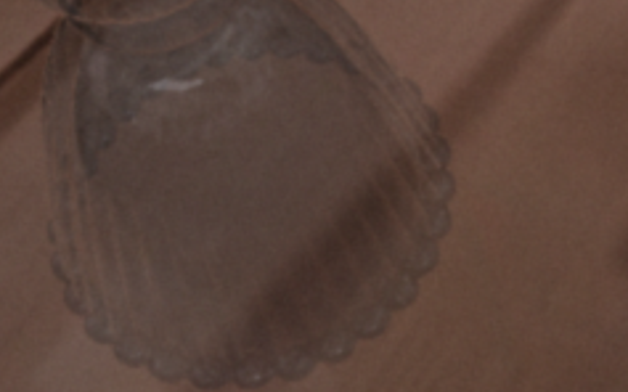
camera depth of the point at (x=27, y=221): 19 centimetres
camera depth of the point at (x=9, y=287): 19 centimetres
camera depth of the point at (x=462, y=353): 17 centimetres
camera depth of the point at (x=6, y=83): 21 centimetres
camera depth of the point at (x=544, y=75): 19 centimetres
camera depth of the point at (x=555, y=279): 17 centimetres
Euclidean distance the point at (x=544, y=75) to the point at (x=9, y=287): 10 centimetres
